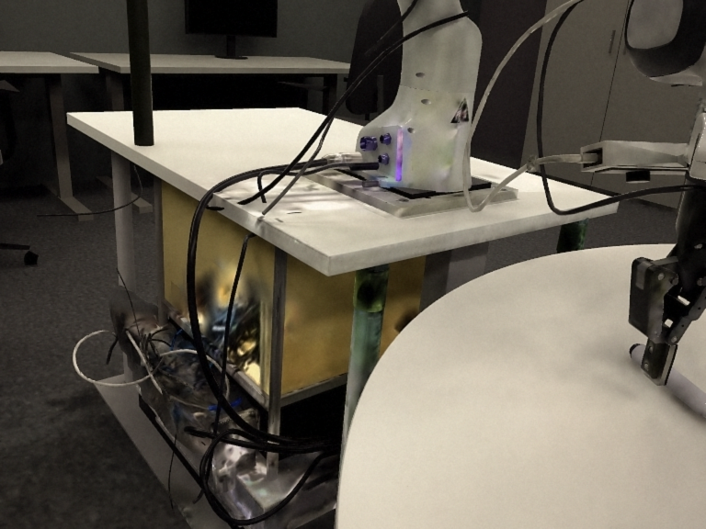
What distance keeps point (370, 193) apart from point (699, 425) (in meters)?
0.528

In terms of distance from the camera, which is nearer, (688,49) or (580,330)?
(688,49)

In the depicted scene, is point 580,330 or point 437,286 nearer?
point 580,330

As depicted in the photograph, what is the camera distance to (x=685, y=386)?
1.708 ft

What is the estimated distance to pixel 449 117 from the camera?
0.894 metres

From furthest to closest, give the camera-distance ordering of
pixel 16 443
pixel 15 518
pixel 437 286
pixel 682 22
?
pixel 16 443 > pixel 15 518 > pixel 437 286 > pixel 682 22

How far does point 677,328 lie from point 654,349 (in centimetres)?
2.6

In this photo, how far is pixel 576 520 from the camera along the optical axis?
1.280ft

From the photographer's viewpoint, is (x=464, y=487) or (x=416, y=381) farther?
(x=416, y=381)

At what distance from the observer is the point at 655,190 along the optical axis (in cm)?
46.9

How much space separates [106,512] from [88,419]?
13.96 inches

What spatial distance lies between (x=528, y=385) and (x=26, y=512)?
3.985 ft

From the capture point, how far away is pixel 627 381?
552mm

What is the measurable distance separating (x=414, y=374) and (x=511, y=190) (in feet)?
1.745

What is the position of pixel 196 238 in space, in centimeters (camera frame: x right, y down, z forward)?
(-21.0, -3.5, 85.1)

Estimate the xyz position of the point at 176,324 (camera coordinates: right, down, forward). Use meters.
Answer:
(-0.346, 0.118, 1.248)

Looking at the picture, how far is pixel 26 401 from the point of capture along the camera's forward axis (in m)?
1.683

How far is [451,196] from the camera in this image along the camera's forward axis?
3.025 ft

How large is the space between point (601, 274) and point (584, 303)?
111 mm

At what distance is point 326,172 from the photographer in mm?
1001

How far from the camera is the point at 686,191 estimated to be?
1.569 ft

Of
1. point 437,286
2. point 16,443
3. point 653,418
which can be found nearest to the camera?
point 653,418

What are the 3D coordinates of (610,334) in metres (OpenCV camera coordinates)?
(0.259, 0.071, 0.636)
